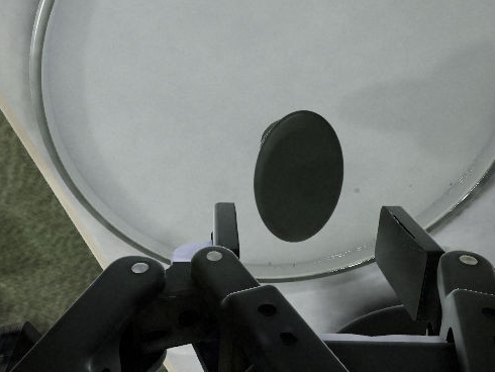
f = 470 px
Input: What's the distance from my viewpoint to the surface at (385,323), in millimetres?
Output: 308
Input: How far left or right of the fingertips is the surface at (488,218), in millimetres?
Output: right by 129
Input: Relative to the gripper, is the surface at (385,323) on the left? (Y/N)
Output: N.
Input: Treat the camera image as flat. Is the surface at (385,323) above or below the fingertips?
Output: Below.
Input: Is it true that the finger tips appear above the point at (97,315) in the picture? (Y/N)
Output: Y.
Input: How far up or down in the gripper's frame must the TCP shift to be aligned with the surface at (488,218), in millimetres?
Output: down by 45
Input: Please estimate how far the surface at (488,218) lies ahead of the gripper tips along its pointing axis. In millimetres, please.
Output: 100
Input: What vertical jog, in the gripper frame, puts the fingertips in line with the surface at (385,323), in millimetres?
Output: down by 121
